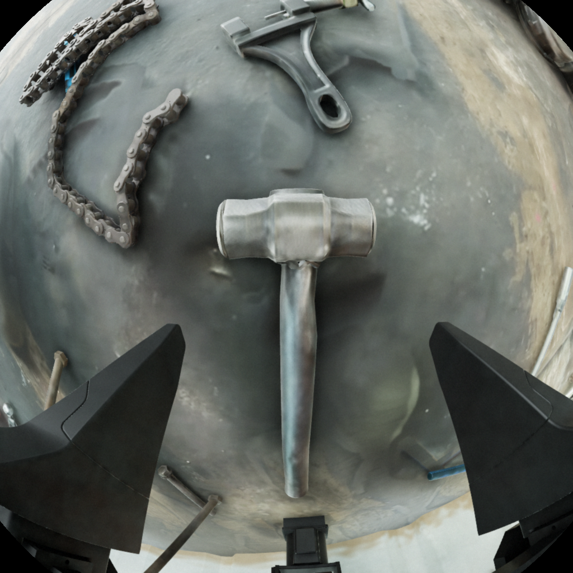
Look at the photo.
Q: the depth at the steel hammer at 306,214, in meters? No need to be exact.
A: 0.13 meters.
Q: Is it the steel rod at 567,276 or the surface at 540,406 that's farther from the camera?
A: The steel rod at 567,276.
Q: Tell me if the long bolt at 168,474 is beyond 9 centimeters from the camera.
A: Yes.
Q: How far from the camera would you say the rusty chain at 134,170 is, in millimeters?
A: 139 millimeters.
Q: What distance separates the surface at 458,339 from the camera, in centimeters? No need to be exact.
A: 6 centimeters.
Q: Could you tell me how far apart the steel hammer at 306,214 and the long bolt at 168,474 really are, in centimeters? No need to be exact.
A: 31 centimeters.
